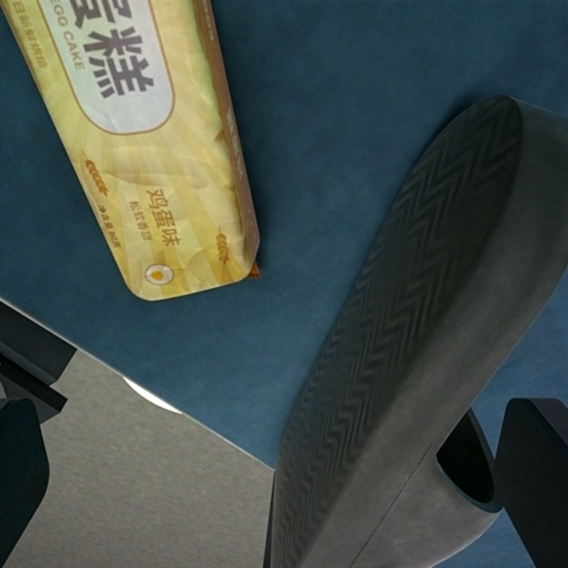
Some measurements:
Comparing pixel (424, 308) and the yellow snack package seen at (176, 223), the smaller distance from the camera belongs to pixel (424, 308).
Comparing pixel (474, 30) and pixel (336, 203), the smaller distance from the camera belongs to pixel (474, 30).
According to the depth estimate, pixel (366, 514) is 6.9 in from the camera.
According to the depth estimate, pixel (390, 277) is 7.1 in from the camera.
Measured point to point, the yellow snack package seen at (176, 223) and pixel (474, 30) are 5.0 in apart.
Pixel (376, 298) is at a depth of 7.4 in.
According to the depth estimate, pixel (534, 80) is 6.7 in from the camera.
